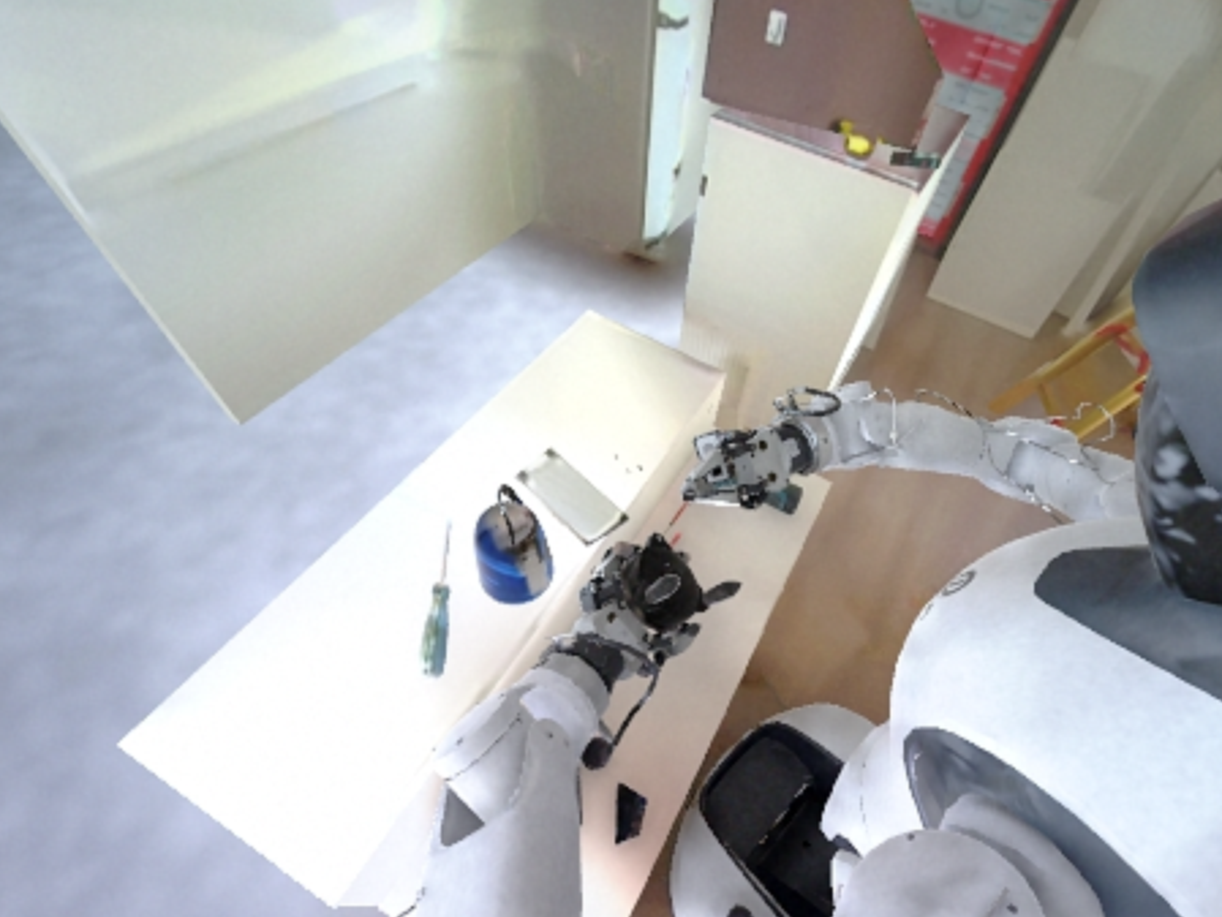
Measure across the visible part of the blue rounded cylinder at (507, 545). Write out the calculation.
True size ≈ 8.4 cm
Edges: (474, 552), (546, 537)
Size in the image = √((546 - 474)² + (552 - 537)²) = 74 px
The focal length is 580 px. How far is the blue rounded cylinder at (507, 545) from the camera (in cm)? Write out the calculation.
Distance from the camera = focal length · true size / size in the image = 580 · 8.4 / 74 = 65.8 cm
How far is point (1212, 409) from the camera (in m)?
0.26
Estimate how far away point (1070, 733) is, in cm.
34.9
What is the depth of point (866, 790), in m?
0.69
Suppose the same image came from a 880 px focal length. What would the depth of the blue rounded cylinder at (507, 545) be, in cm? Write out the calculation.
Distance from the camera = focal length · true size / size in the image = 880 · 8.4 / 74 = 99.9 cm
